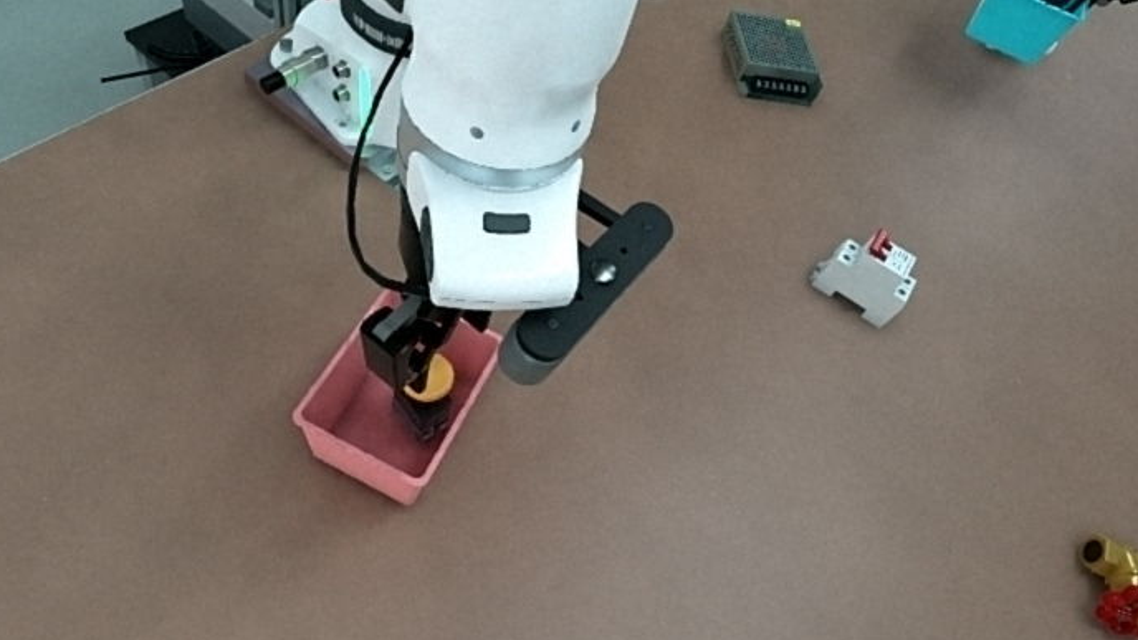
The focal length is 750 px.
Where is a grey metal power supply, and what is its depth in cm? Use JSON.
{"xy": [788, 78], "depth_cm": 96.6}
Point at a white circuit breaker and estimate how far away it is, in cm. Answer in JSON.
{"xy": [884, 277], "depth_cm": 73.9}
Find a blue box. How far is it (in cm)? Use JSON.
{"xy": [998, 27], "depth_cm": 94.0}
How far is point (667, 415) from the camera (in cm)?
67.5
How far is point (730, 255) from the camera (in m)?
0.803
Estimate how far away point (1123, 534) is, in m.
0.689
